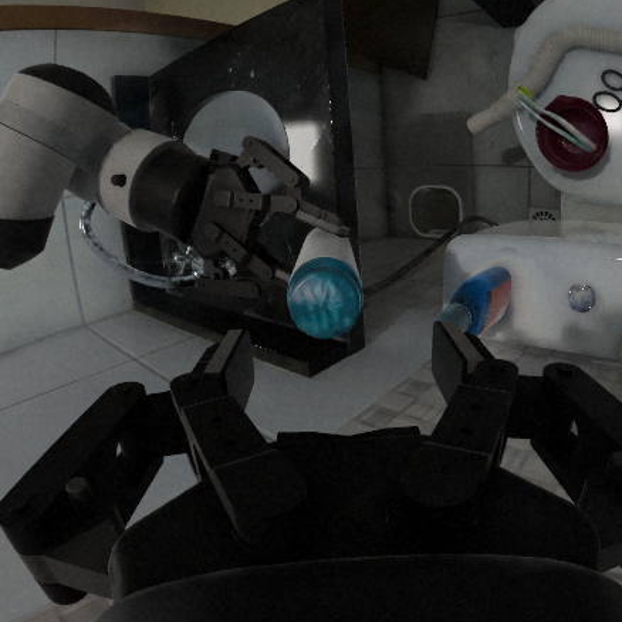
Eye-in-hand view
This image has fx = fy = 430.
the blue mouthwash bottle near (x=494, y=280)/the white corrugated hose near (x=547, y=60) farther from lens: white corrugated hose
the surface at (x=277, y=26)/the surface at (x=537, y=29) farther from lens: surface at (x=537, y=29)
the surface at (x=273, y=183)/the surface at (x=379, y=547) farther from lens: surface at (x=273, y=183)
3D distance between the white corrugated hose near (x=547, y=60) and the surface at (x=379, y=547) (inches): 32.5
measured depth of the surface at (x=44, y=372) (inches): 22.1
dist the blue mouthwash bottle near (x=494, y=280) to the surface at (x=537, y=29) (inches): 22.3
